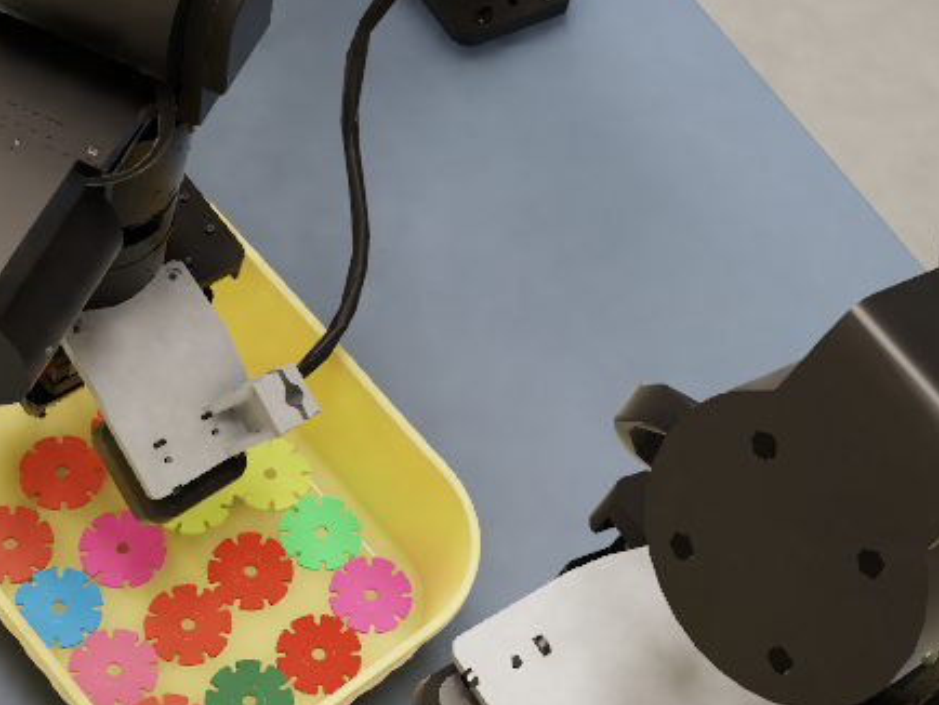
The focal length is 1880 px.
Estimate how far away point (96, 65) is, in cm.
55.3
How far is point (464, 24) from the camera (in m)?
0.901
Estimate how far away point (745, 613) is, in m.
0.324
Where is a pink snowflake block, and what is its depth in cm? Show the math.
Pixel: (126, 656)
Edge pixels: (88, 633), (142, 700)
Size in pixels = √((142 − 88)² + (700 − 633)²) = 86 px
Actual size ≈ 3.3 cm
Distance from the camera = focal length × actual size ÷ size in pixels = 1880 × 3.3 ÷ 86 = 72.1 cm
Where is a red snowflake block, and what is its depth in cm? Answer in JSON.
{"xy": [342, 664], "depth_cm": 72.1}
